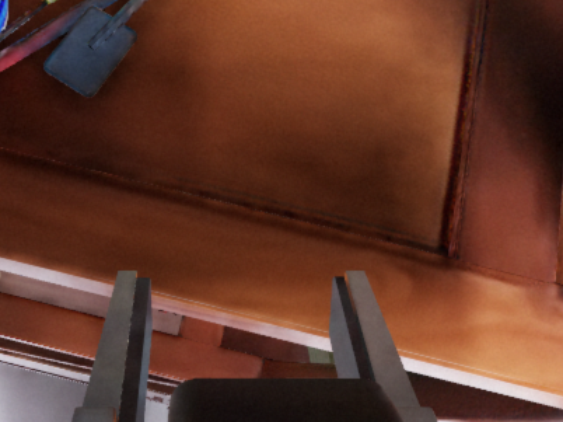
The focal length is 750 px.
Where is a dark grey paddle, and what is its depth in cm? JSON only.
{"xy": [79, 59], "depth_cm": 22.5}
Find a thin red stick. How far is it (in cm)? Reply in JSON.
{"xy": [28, 46], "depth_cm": 22.7}
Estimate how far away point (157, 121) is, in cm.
22.6
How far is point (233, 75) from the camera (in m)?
0.23
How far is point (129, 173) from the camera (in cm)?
22.0
